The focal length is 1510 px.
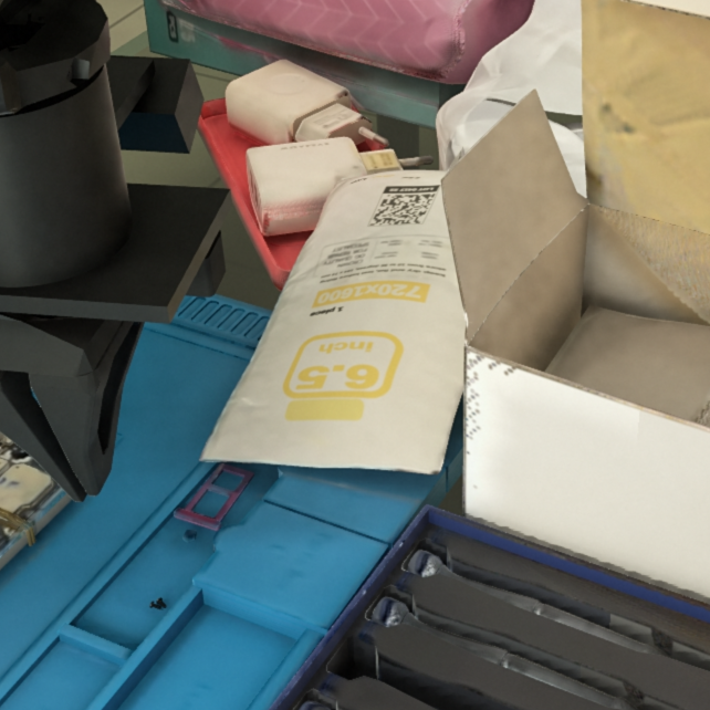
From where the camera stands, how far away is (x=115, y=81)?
503 millimetres

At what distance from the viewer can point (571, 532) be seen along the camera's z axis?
1.618ft

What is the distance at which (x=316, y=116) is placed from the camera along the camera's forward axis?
0.741 metres

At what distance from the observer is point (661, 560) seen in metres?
0.479

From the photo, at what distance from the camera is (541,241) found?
511 millimetres

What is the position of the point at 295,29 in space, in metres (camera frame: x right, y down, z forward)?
(-0.030, -0.165, 0.762)

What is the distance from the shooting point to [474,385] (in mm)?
478

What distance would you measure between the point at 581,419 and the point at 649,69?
11.9cm

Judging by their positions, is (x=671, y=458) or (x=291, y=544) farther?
(x=291, y=544)

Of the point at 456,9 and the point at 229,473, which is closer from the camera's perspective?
the point at 229,473

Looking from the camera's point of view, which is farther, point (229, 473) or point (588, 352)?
point (229, 473)

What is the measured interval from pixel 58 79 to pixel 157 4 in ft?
1.491

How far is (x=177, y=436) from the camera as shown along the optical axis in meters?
0.587

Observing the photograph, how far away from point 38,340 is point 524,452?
0.514ft

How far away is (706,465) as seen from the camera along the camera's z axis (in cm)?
44.6

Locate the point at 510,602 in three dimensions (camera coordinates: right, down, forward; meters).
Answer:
(0.051, 0.081, 0.493)

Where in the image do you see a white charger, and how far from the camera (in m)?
[312,175], 0.680 m

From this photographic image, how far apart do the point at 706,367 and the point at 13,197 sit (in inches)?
9.21
